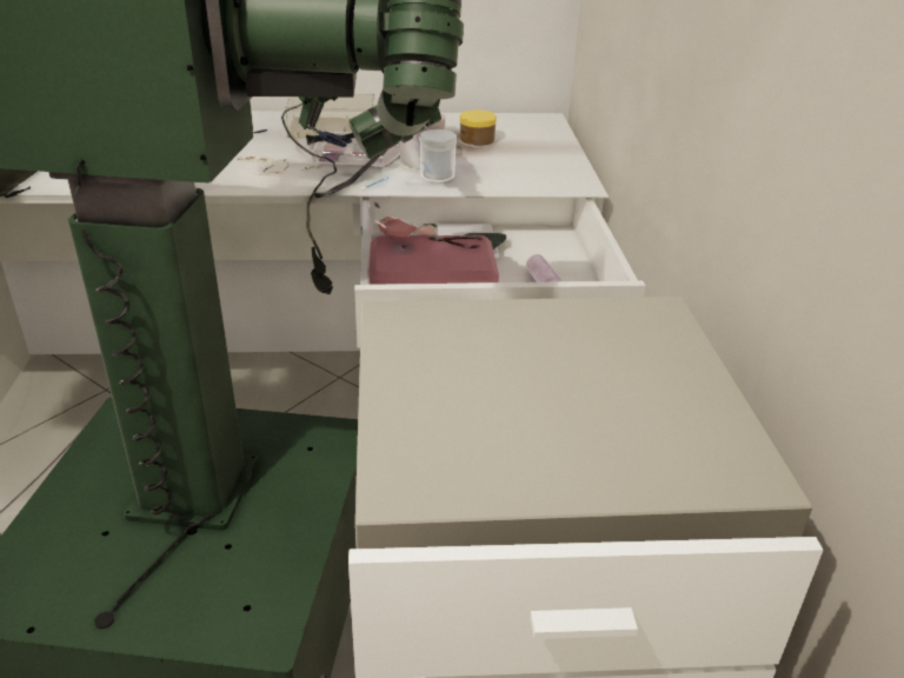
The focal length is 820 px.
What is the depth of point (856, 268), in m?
0.841
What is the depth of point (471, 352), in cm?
102.7
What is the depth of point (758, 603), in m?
0.816
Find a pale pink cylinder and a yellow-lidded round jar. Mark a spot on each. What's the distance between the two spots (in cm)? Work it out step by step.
Pale pink cylinder: pixel (543, 276), depth ≈ 147.8 cm
Yellow-lidded round jar: pixel (474, 138), depth ≈ 181.6 cm
Gap in the image plane ≈ 35.2 cm
Depth gap = 181.6 - 147.8 = 33.8 cm
Distance = √(gap in the image plane² + depth gap²) = √(35.2² + 33.8²) = 48.8 cm
